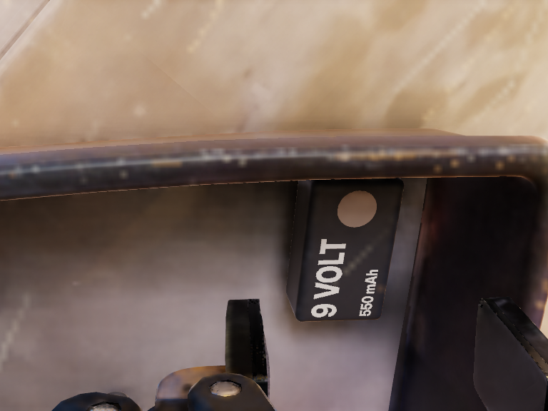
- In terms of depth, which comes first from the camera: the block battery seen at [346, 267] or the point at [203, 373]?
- The point at [203, 373]
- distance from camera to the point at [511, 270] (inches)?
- ~7.9 inches
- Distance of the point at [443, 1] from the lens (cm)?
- ~21.0 centimeters
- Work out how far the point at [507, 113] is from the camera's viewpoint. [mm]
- ~229 millimeters
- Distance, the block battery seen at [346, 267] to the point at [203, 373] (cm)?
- ~8.7 centimeters
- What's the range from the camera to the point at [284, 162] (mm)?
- ~165 millimeters
